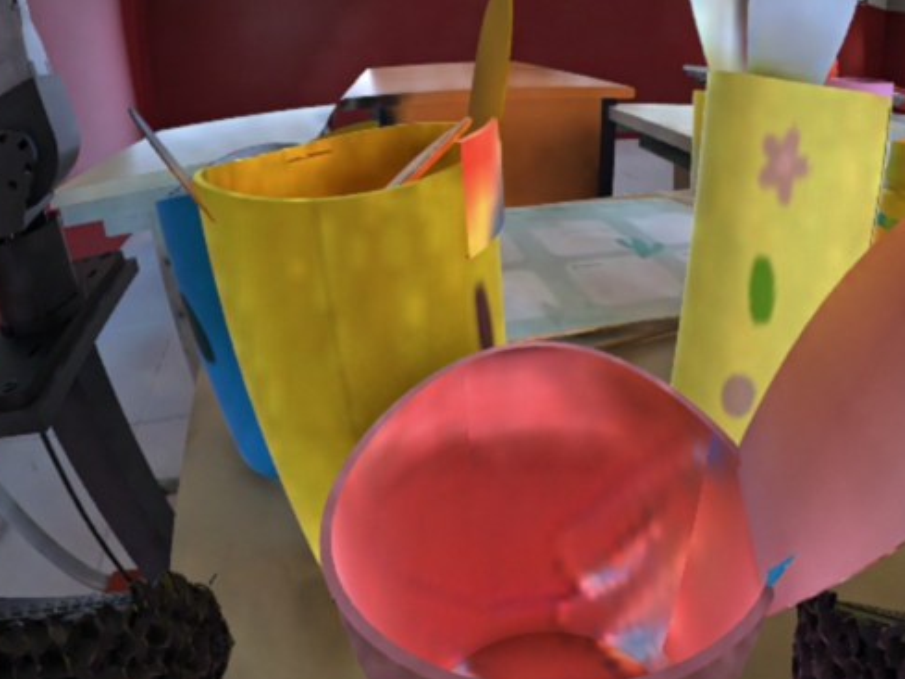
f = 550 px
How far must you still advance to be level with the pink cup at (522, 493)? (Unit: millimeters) Around 39mm to go.
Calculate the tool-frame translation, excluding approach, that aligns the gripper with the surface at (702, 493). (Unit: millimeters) Move 35mm to the right and 18mm up.
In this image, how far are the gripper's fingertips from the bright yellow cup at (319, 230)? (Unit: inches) Around 2.9in, I'd say.
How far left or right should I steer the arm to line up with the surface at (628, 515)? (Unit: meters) 0.025m to the right or so.
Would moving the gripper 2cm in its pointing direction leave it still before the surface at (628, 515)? Yes
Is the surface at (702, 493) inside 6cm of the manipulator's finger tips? Yes
